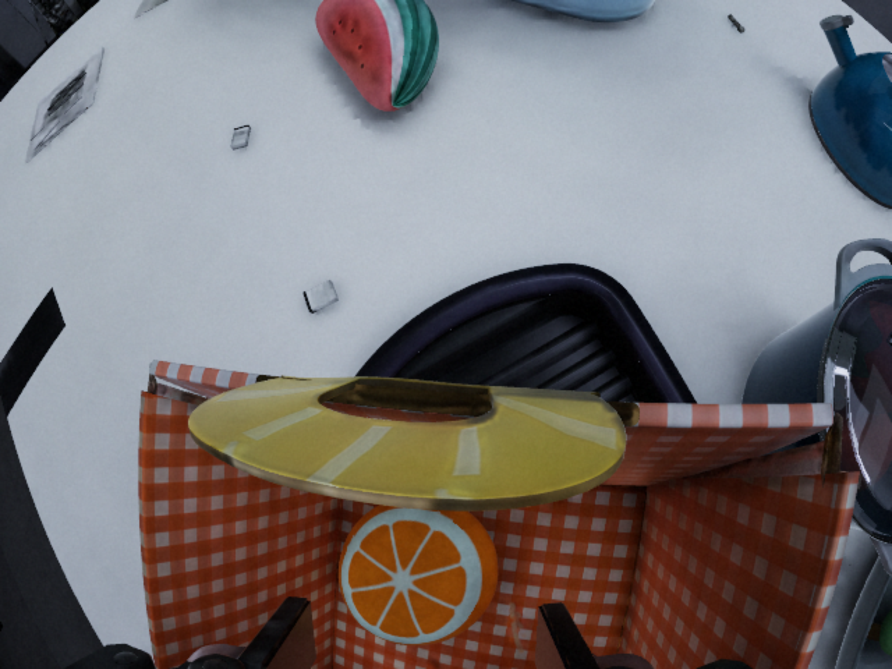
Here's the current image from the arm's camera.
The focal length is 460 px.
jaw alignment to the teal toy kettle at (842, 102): 28.2 centimeters right, 25.4 centimeters up
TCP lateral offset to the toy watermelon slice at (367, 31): 4.3 centimeters left
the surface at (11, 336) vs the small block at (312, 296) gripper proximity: the small block at (312, 296)
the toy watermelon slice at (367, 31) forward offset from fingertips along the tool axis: 9.8 centimeters
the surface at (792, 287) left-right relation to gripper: right
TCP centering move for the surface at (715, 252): 16.2 centimeters right, 14.3 centimeters up
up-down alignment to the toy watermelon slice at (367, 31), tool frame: 28.4 centimeters up
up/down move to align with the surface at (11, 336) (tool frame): 10.0 centimeters up
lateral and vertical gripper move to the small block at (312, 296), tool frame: 6.8 centimeters left, 11.9 centimeters up
